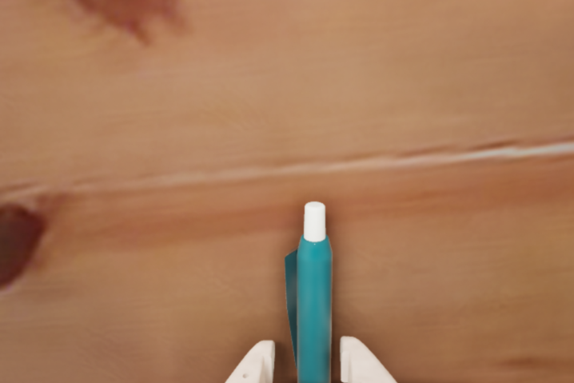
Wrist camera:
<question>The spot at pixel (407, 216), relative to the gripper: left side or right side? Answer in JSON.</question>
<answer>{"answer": "right"}</answer>
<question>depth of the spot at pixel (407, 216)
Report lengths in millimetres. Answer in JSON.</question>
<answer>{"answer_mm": 98}</answer>
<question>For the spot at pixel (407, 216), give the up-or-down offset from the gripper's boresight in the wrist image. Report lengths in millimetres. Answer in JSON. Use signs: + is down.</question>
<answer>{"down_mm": -40}</answer>
